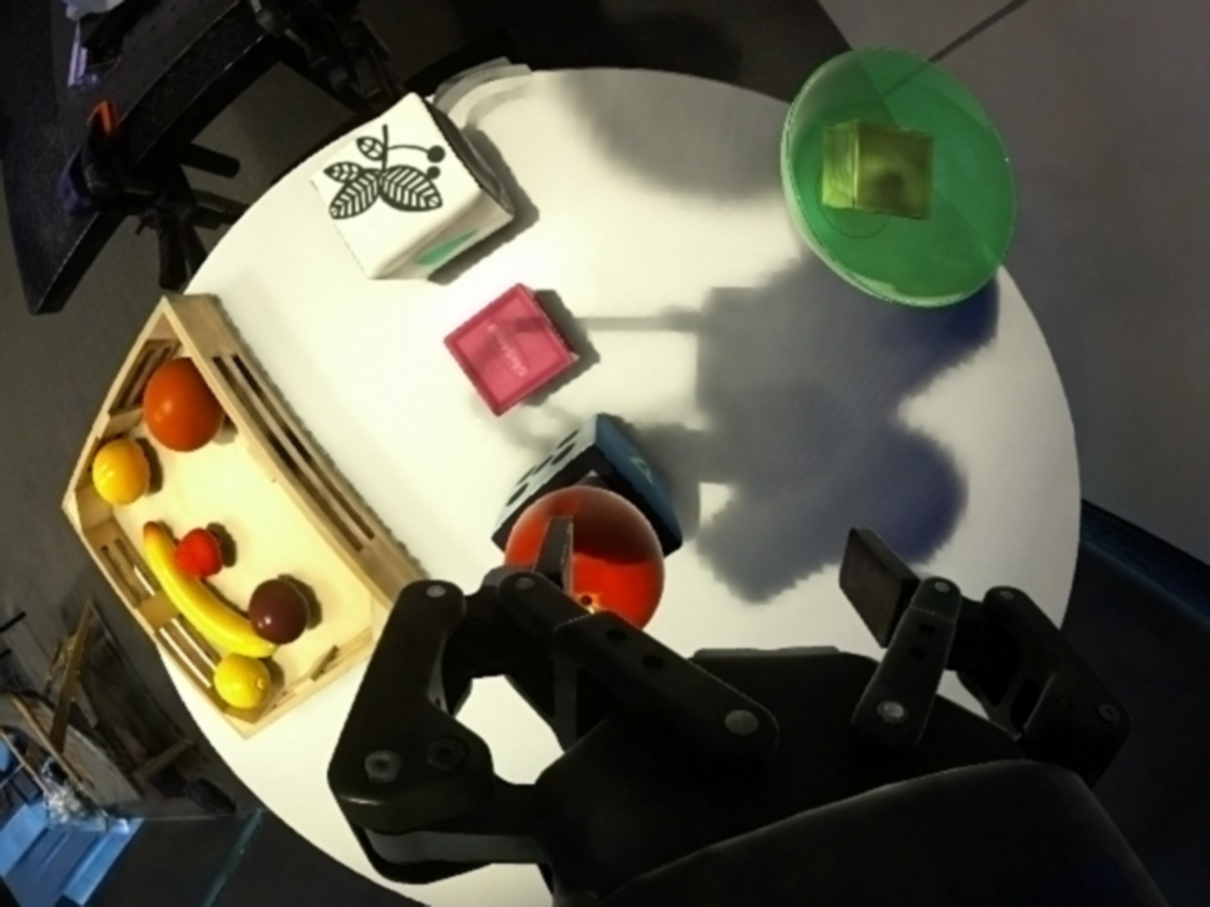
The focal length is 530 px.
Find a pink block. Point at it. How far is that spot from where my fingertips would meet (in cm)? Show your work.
Where the fingertips would meet: pixel (708, 531), depth: about 16.8 cm
Pink block: pixel (517, 356), depth: about 28.2 cm
Ahead = object depth - fingertip depth = 28.2 - 16.8 = 11.4 cm
Right of the fingertips: about -8.2 cm
Down from the fingertips: about -7.9 cm
Total distance = sqrt(ahead^2 + right^2 + down^2) = sqrt(11.4^2 + (-8.2)^2 + (-7.9)^2) = 16.1 cm
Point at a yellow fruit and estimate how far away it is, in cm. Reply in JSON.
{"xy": [121, 479], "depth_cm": 31.1}
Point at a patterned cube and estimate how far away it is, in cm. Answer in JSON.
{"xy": [424, 178], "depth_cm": 23.0}
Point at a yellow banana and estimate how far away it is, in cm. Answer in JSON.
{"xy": [186, 584], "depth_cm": 35.7}
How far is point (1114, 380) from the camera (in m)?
0.637
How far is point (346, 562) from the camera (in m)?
0.317
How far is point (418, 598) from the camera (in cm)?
10.1
